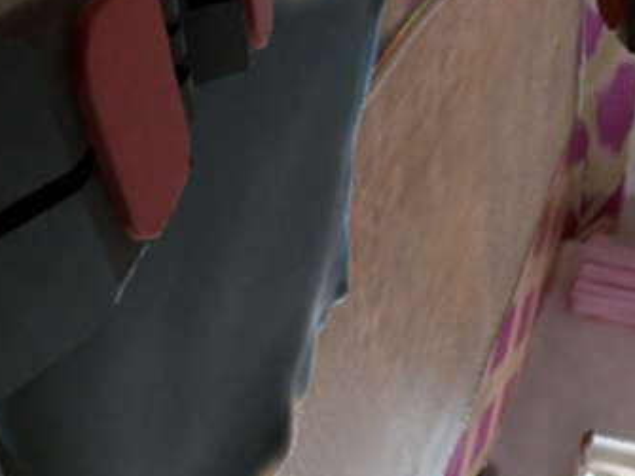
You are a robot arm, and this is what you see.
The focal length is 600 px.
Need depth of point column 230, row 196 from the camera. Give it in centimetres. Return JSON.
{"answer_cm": 21.8}
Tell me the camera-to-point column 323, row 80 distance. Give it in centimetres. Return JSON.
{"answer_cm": 26.2}
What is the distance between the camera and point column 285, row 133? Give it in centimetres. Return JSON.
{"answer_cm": 24.6}
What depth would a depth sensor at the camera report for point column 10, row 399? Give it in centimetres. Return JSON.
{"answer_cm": 12.0}
